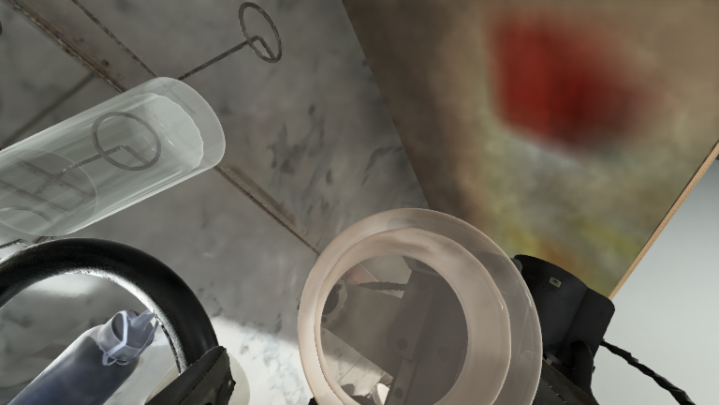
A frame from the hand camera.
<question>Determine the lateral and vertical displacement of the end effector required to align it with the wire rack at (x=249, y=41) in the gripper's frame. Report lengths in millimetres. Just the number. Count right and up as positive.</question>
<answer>(-77, +98)</answer>
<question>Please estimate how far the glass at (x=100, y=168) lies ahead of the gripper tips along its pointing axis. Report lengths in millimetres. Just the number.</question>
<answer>88</answer>
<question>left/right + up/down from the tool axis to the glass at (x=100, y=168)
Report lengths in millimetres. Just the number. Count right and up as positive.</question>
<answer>(-148, +34)</answer>
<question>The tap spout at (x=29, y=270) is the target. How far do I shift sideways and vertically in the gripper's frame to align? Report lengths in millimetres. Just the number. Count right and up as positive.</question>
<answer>(-185, -16)</answer>
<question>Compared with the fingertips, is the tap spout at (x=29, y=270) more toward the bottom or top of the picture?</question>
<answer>Top</answer>
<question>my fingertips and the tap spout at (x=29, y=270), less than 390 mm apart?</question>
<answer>Yes</answer>
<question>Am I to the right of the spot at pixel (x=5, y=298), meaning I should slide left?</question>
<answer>Yes</answer>
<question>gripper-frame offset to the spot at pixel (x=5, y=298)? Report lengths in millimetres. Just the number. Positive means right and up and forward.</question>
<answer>(-206, -35, +60)</answer>
